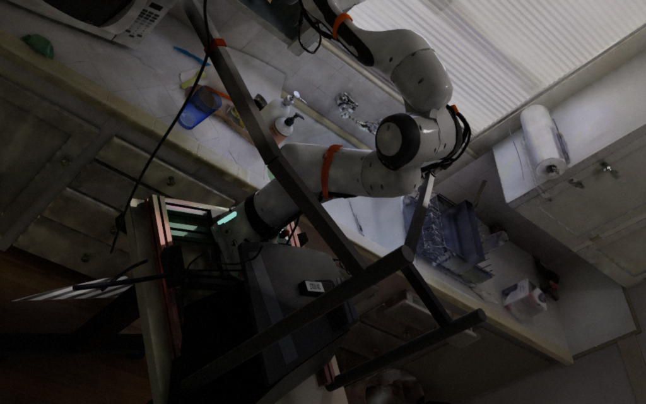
[INFO] depth to the dish rack at (458, 249): 2.80m
[INFO] depth to point (316, 194): 1.73m
[INFO] depth to the drinking glass at (204, 96): 2.13m
[INFO] depth to the cabinet door at (622, 259): 3.03m
